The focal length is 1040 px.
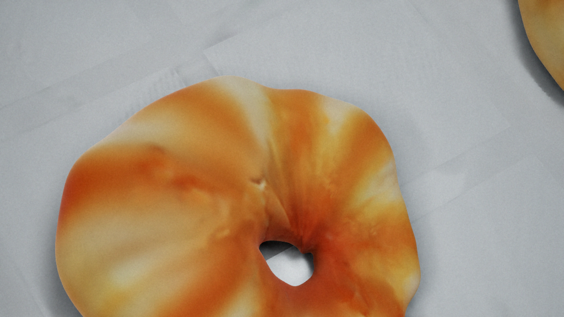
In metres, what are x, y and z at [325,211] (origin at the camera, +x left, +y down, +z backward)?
(-0.013, 0.016, -0.311)

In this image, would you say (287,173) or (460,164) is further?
(460,164)

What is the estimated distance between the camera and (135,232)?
0.914 ft

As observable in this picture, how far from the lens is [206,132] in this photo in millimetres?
295

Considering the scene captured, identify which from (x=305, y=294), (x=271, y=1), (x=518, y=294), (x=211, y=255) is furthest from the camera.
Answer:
(x=271, y=1)

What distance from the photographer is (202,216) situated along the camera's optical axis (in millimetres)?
282

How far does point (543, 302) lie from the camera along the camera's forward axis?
0.327 meters

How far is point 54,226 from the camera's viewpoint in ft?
1.068

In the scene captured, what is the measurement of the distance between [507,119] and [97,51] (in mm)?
142

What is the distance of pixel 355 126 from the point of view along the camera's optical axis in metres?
0.315

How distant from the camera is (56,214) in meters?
0.327

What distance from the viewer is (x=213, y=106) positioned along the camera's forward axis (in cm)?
30.0

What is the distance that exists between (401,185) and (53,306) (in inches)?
4.61

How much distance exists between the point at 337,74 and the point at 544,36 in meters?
0.072

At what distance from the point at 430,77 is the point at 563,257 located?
7.7 centimetres

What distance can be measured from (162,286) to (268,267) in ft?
0.111

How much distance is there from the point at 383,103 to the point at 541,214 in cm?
6.4

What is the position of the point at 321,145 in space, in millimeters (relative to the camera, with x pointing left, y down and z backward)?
(-12, -4, -309)

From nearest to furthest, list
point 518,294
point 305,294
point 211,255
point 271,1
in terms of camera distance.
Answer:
1. point 211,255
2. point 305,294
3. point 518,294
4. point 271,1

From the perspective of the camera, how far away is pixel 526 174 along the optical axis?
34.7 cm

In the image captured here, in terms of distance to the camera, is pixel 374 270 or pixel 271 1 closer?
pixel 374 270

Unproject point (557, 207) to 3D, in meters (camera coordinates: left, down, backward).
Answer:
(-0.090, 0.016, -0.343)

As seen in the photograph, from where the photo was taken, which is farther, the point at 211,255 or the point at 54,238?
the point at 54,238
